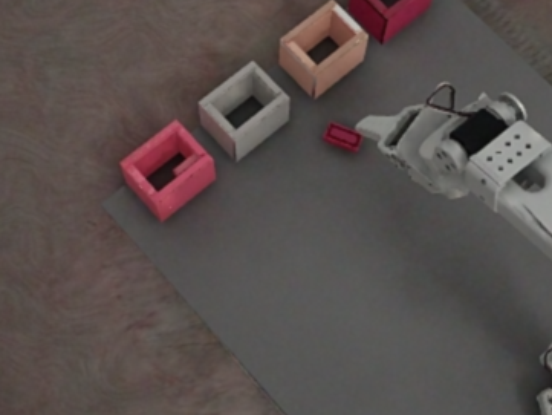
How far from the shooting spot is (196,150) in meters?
0.848

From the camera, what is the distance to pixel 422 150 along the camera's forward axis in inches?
27.80

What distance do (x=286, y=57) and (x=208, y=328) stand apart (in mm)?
249

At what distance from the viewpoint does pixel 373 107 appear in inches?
36.08

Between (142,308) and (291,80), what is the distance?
24.7 centimetres

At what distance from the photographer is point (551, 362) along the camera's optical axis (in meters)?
0.784

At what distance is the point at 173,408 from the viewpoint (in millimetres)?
832

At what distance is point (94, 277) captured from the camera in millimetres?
866

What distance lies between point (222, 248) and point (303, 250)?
2.75 inches

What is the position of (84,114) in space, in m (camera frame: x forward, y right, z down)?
(0.915, -0.172, -0.084)

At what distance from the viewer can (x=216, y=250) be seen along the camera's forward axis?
871mm

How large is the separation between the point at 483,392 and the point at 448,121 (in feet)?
0.804

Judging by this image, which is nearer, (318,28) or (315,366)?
(315,366)

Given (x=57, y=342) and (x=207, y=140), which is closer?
(x=57, y=342)

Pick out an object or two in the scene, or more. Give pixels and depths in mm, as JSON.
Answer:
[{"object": "peach box", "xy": [315, 78], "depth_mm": 879}, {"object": "small red brick", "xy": [352, 141], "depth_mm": 893}, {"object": "white box", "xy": [260, 126], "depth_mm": 869}, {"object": "dark magenta box", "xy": [367, 8], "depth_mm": 911}, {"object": "pink box", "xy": [184, 182], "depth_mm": 842}]

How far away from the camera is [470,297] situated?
86.1 cm

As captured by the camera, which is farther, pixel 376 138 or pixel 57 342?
pixel 57 342

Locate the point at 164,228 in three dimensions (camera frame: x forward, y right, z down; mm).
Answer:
(877, -96, 18)
